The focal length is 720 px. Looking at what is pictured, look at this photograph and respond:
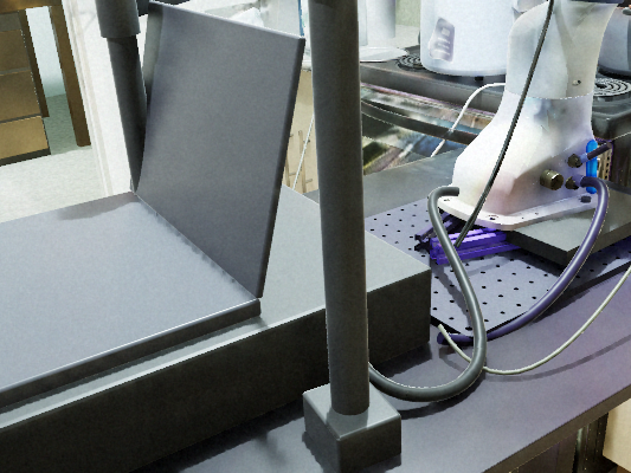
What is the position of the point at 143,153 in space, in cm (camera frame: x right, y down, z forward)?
(-20.0, -9.7, 83.3)

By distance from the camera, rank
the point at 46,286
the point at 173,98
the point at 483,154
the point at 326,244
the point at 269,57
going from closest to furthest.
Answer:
1. the point at 326,244
2. the point at 269,57
3. the point at 46,286
4. the point at 173,98
5. the point at 483,154

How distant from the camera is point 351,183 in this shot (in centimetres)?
50.0

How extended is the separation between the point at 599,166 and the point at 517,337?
0.64 meters

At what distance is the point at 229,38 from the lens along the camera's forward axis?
2.145ft

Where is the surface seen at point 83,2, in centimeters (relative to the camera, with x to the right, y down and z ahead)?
(-72.0, -72.5, 222.0)

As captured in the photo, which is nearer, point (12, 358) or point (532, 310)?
point (12, 358)

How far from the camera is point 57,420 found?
536 millimetres

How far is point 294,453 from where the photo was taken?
1.981 ft

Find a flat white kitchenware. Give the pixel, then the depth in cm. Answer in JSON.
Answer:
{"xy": [388, 52], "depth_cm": 177.4}

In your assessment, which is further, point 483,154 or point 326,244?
point 483,154

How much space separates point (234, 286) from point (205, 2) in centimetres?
203.8

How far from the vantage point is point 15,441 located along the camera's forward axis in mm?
523

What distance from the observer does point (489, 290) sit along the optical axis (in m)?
0.81

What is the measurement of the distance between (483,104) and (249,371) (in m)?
0.99

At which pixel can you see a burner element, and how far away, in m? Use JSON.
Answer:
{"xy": [611, 86], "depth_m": 1.395}

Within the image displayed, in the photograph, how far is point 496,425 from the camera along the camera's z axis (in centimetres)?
62.5

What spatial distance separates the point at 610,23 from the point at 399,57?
493 mm

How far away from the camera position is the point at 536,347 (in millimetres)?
728
